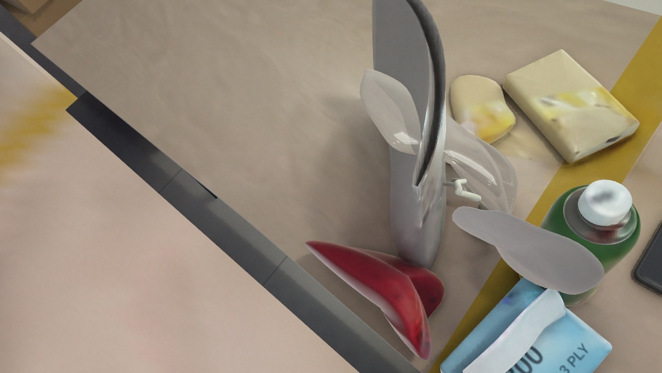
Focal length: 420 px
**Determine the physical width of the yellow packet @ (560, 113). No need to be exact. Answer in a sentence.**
I'd put it at 4 in.

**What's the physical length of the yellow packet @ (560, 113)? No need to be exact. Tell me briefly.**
About 6 in, I think.

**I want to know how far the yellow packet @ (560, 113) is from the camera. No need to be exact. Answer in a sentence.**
The camera is 20 in from the yellow packet @ (560, 113).

